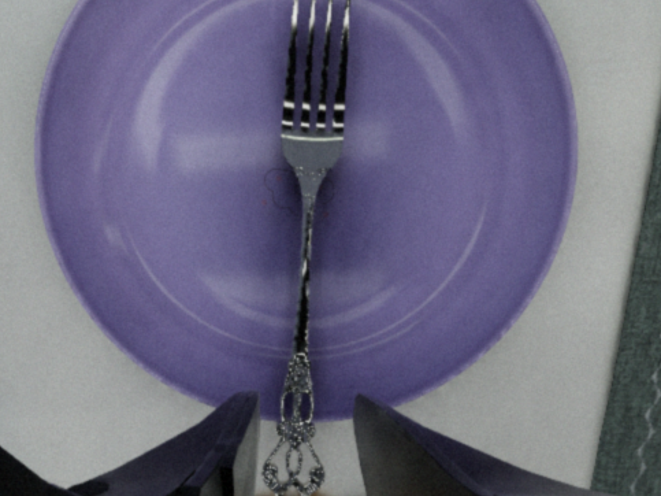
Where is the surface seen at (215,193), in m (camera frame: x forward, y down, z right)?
(0.149, -0.024, -0.052)

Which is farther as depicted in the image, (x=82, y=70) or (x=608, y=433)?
(x=608, y=433)

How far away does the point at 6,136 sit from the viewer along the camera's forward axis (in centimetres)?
13.6

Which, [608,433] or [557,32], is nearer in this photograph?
[557,32]

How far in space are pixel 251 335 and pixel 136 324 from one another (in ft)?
0.17

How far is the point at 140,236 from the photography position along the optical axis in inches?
5.90

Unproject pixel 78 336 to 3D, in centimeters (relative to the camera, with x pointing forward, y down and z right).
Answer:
(16.7, 4.5, -12.9)

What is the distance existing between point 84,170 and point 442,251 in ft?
0.52

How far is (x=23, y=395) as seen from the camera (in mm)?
173

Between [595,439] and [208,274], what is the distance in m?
0.22

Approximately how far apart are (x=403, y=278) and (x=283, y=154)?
0.259 feet

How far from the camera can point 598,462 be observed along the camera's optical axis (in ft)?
0.69

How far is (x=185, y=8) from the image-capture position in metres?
0.12

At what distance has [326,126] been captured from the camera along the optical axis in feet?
0.48

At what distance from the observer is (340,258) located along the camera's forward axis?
163 mm

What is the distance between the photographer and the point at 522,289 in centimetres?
15.1

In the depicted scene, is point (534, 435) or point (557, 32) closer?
point (557, 32)
